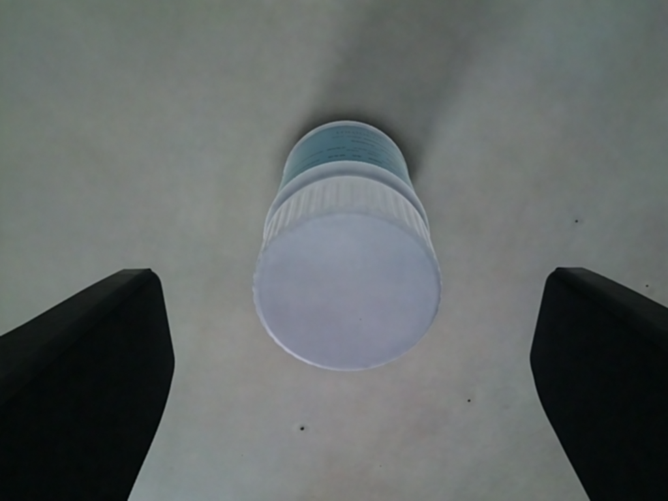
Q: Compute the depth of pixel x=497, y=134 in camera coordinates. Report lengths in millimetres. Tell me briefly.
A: It's roughly 155 millimetres from the lens.
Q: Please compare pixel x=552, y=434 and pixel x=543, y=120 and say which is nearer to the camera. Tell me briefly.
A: Pixel x=543, y=120 is in front.
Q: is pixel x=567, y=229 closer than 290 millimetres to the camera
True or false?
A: true
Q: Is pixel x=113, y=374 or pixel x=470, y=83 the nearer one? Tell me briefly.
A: Closer: pixel x=113, y=374
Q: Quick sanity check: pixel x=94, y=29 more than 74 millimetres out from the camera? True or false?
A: true
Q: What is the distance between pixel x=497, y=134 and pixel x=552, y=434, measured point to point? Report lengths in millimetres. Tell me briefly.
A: Around 123 millimetres.
